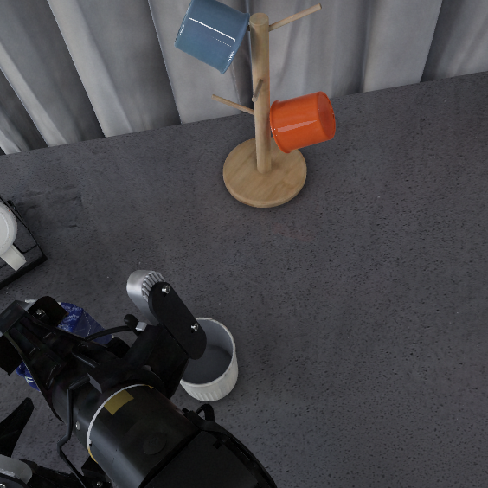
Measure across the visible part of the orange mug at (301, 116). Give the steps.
Actual span ≈ 6.6 cm
Opposite edges: (297, 96), (308, 146)
Apparent span = √((308 − 297)² + (146 − 96)²) = 51 px
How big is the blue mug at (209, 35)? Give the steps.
Actual span ≈ 6.7 cm
Opposite edges: (199, 60), (224, 3)
Apparent span = √((224 − 199)² + (60 − 3)²) = 62 px
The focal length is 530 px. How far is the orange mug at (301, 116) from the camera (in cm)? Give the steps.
Distance from the camera = focal length × actual span / apparent span = 530 × 6.6 / 51 = 68.6 cm
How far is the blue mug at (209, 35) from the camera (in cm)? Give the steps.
Distance from the camera = focal length × actual span / apparent span = 530 × 6.7 / 62 = 57.3 cm
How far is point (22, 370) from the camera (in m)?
0.533
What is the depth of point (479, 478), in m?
0.599
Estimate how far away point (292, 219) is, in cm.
79.0
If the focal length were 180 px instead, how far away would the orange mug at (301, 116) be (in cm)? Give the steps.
Distance from the camera = focal length × actual span / apparent span = 180 × 6.6 / 51 = 23.3 cm
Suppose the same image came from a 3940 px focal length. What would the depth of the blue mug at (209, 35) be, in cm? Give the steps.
Distance from the camera = focal length × actual span / apparent span = 3940 × 6.7 / 62 = 425.8 cm
